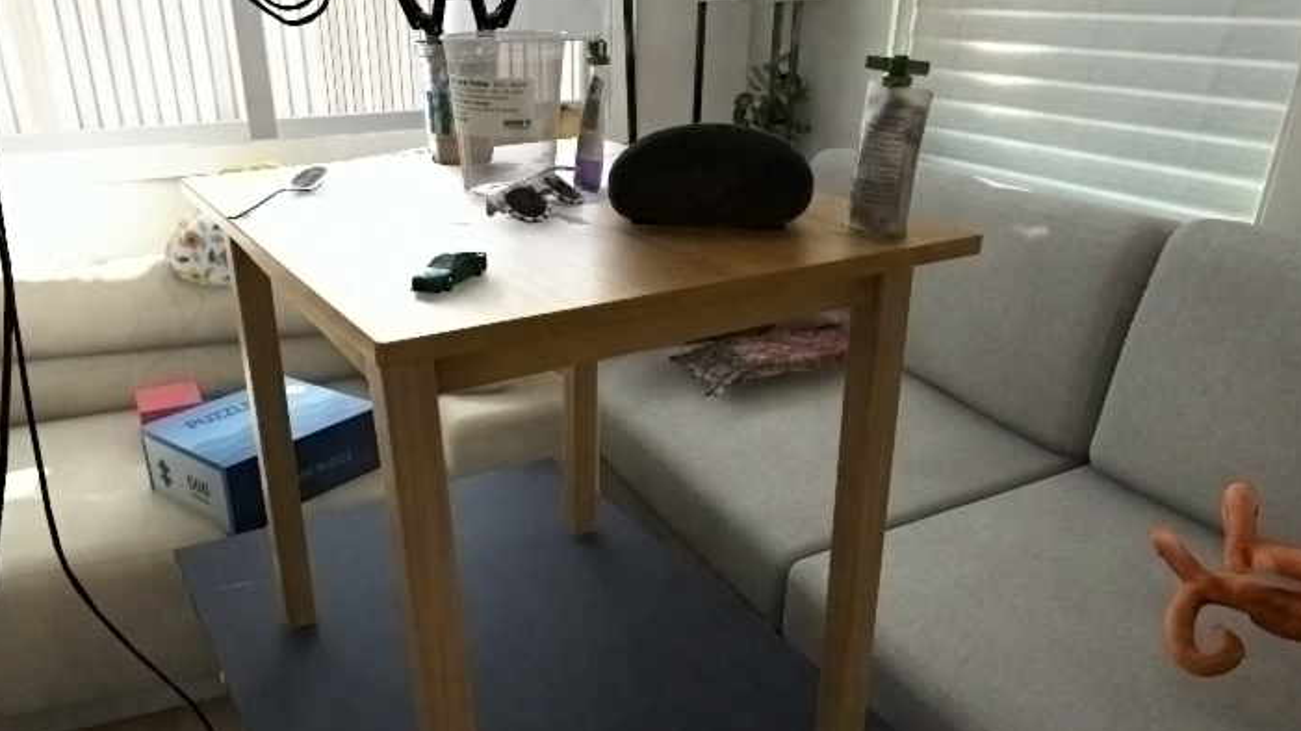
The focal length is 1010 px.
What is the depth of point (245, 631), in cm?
125.0
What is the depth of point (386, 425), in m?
0.65
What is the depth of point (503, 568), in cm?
137.1
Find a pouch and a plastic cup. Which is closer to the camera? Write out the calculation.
Pouch: pixel (893, 117), depth: about 76.1 cm
Plastic cup: pixel (496, 82), depth: about 88.1 cm
Depths: 76.1 < 88.1
Closer to the camera: pouch
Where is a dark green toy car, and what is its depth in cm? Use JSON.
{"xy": [446, 268], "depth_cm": 67.8}
